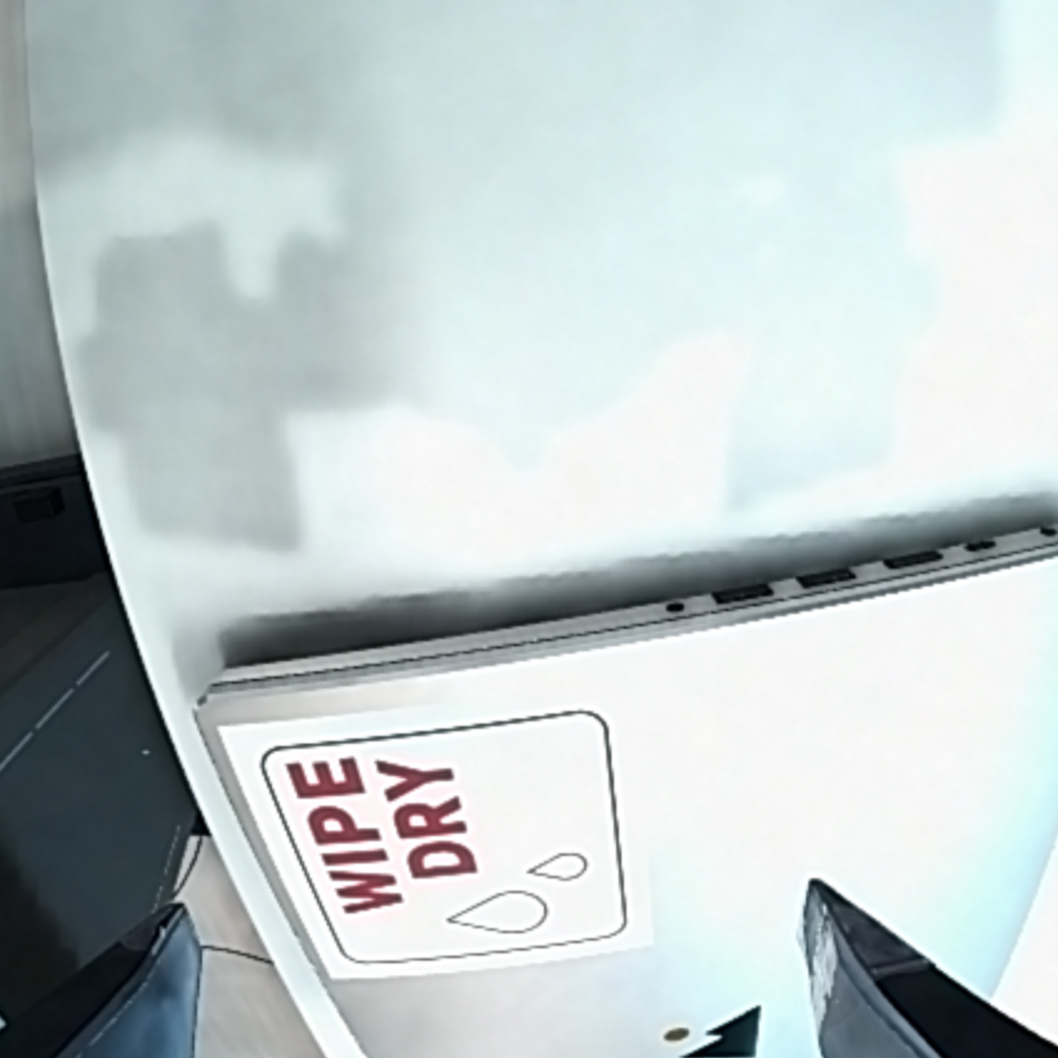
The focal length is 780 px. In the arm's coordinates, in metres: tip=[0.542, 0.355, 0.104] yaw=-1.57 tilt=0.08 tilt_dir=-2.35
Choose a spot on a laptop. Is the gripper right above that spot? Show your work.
Laptop: pixel (595, 1009)
Spot straight below the gripper: (481, 693)
Error right in the picture ~ 0.021 m
Error up in the picture ~ -0.118 m
Picture right, in the arm's axes = (cos(yaw), sin(yaw)) = (cos(-1.57), sin(-1.57)) = (0.001, -1.000)
Picture up, in the arm's axes = (-sin(yaw), cos(yaw)) = (1.000, 0.001)
Move = error right * picture right + error up * picture up = 0.021 * (0.001, -1.000) + (-0.118) * (1.000, 0.001) = (-0.118, -0.021) m
Target = tip + move = (0.542, 0.355) + (-0.118, -0.021) = (0.424, 0.334) m
Distance to move = sqrt((-0.118)**2 + (-0.021)**2) = 0.120 m
Lined up (within 0.02 m)? 0.120 >= 0.02, so no
